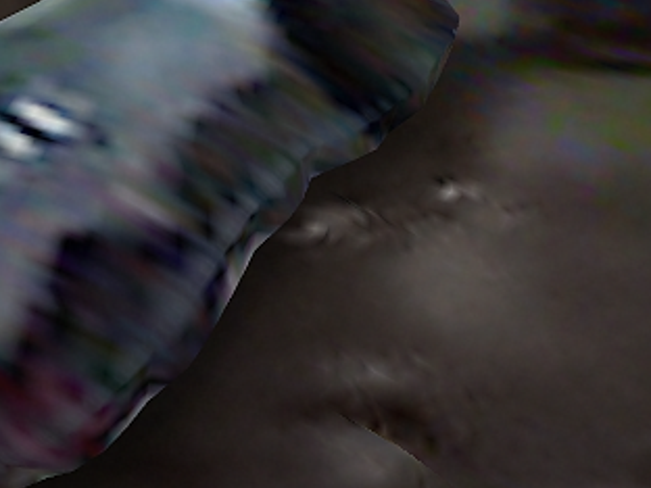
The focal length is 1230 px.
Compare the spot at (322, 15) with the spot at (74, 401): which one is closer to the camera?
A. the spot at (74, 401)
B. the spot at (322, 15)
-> A. the spot at (74, 401)
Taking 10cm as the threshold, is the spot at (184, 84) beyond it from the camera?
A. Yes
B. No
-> A. Yes
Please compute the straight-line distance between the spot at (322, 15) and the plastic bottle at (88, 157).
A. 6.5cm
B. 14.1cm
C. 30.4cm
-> A. 6.5cm
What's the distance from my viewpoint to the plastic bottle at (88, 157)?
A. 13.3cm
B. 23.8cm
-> B. 23.8cm
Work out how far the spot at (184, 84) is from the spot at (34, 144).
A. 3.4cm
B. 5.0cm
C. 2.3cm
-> A. 3.4cm
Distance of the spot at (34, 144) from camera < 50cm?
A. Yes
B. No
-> A. Yes
